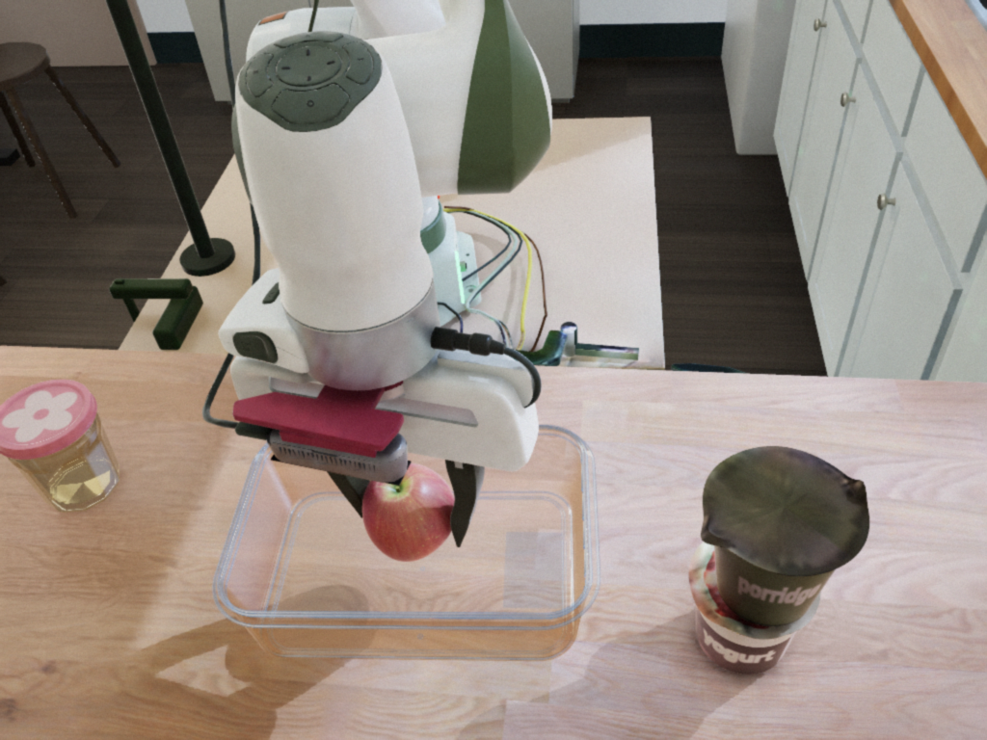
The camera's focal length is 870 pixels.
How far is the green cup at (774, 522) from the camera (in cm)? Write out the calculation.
True span ≈ 11.0 cm
Endpoints: (718, 587), (828, 462)
Span in pixels = √((828 − 718)² + (587 − 462)²) = 167 px
Depth = focal length × true span / span in pixels = 870 × 11.0 / 167 = 57.3 cm
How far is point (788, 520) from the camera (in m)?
0.527
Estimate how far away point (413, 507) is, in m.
0.611
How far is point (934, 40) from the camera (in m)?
1.359
